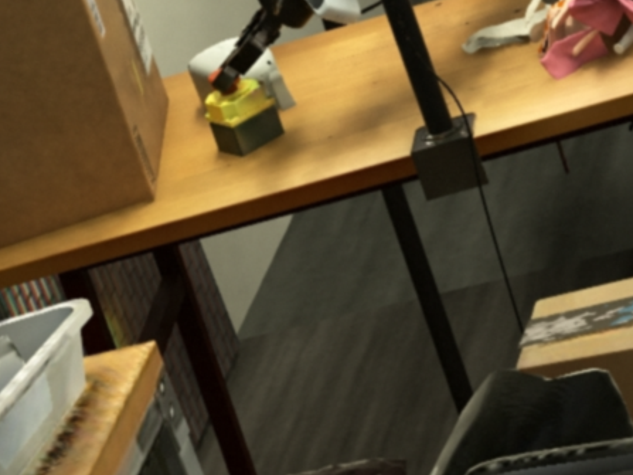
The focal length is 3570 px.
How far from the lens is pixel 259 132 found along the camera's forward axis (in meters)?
4.485

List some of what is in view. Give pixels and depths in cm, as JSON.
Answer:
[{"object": "pink cloth", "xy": [602, 14], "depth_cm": 434.1}, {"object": "stop button", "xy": [245, 104], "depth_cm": 446.9}, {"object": "white cloth", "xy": [499, 37], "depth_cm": 453.5}]

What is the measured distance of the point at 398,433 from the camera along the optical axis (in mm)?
5774

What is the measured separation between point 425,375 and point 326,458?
278 millimetres

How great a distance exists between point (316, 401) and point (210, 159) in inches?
60.78

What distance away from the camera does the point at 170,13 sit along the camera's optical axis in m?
6.472

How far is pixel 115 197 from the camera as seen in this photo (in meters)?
4.437

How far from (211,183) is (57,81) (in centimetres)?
23.0

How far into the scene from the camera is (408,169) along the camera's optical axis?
4.282 m

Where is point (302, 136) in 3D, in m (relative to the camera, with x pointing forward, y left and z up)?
(4.476, 0.018, 0.126)

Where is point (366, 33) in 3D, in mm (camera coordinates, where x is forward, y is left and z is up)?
(4791, -67, 274)

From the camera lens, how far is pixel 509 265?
247.37 inches

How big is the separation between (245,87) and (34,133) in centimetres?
27.9

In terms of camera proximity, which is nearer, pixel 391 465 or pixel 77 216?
pixel 77 216

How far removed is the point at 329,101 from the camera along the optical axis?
4572mm

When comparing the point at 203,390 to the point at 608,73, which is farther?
the point at 203,390

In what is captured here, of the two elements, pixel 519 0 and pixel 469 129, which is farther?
pixel 519 0

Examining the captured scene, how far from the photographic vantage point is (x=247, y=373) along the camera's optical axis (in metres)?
6.224
